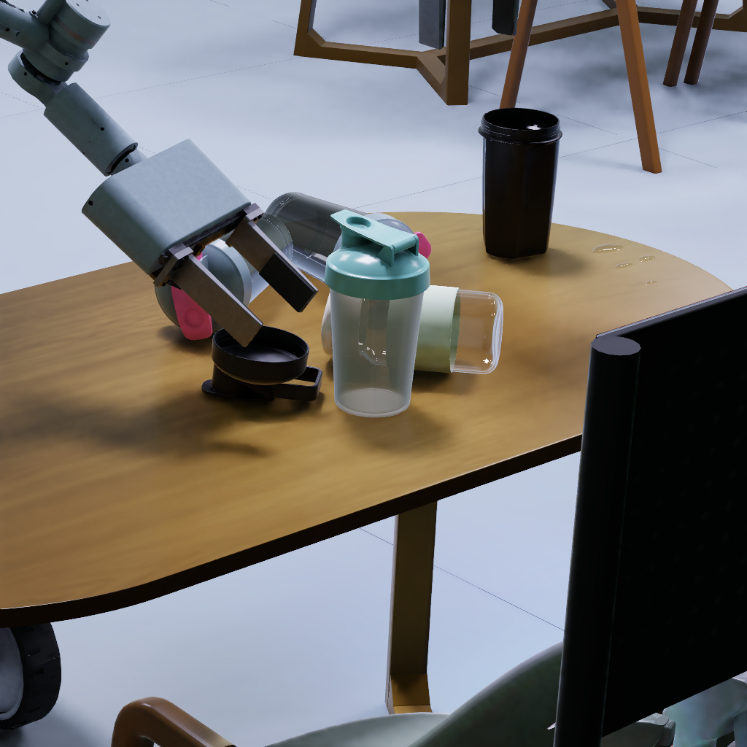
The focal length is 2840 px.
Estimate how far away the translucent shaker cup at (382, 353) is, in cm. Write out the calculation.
Physical span ≈ 7.5 cm
Edge pixels: (332, 352), (415, 355)
Span in pixels = √((415 − 332)² + (355 − 352)²) = 83 px
Depth = focal length × physical span / span in pixels = 2840 × 7.5 / 83 = 256.6 cm
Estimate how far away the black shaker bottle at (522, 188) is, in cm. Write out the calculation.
Physical span ≈ 15.8 cm
Edge pixels: (518, 107), (526, 257)
Span in pixels = √((526 − 518)² + (257 − 107)²) = 150 px
Depth = focal length × physical span / span in pixels = 2840 × 15.8 / 150 = 299.1 cm
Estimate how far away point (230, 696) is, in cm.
331.4
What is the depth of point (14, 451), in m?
2.459
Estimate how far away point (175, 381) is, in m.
2.621
